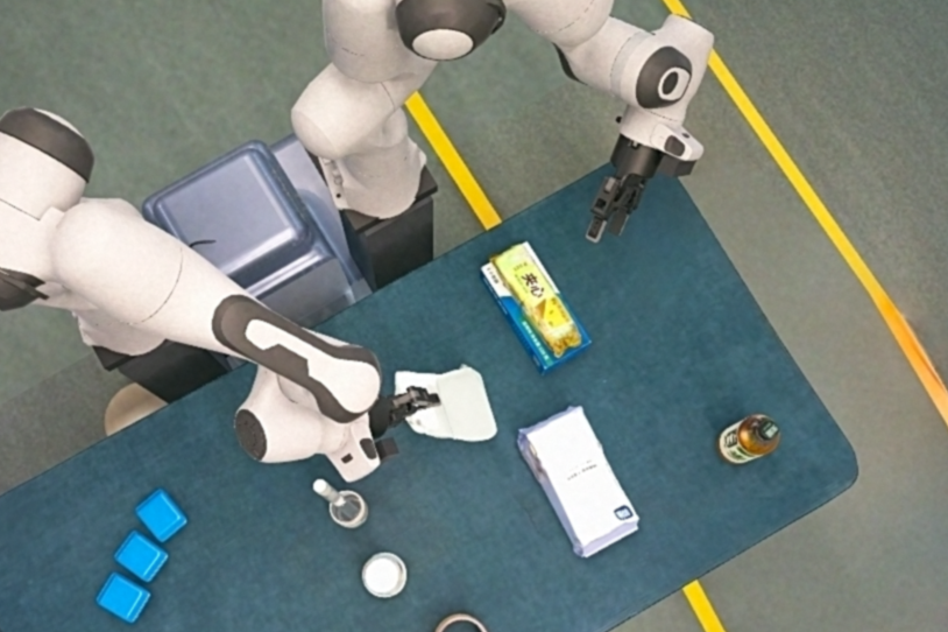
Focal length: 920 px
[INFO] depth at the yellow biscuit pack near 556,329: 5 ft
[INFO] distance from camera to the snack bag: 5 ft
